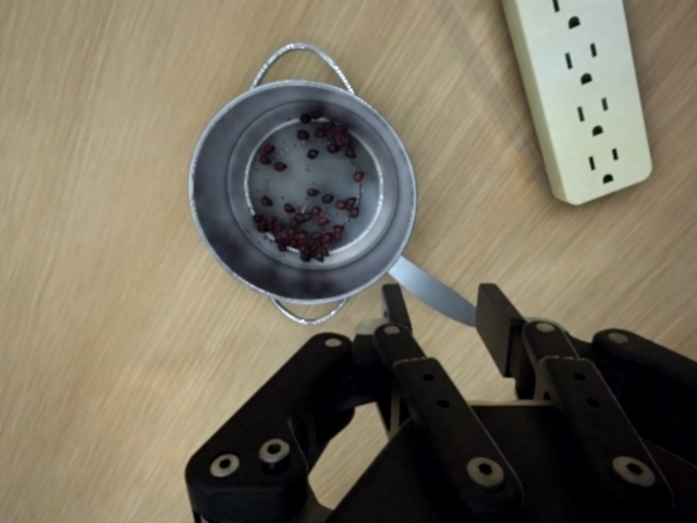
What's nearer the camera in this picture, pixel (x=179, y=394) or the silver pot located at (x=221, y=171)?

silver pot located at (x=221, y=171)

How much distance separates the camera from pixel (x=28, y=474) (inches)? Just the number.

14.9

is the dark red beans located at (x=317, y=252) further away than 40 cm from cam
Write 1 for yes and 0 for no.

0

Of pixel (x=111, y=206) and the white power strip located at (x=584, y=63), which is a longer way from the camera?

pixel (x=111, y=206)

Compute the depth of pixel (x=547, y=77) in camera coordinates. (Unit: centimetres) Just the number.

21.5

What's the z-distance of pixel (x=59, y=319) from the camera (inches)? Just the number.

12.4

